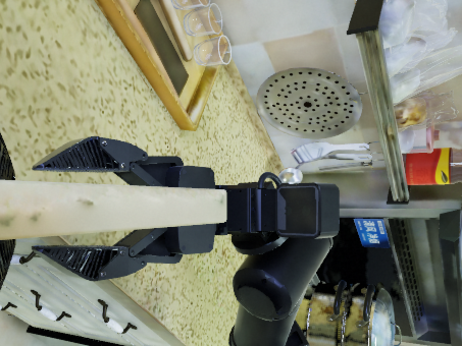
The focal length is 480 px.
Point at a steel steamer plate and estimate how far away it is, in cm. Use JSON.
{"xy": [286, 98], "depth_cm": 110.5}
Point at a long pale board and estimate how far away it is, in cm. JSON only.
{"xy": [21, 207], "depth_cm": 13.6}
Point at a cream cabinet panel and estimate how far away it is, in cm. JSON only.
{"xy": [44, 294], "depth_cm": 111.7}
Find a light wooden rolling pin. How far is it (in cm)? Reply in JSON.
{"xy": [175, 31], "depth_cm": 89.6}
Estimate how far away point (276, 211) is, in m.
0.425
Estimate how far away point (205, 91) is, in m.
0.978
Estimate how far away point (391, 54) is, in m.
0.832
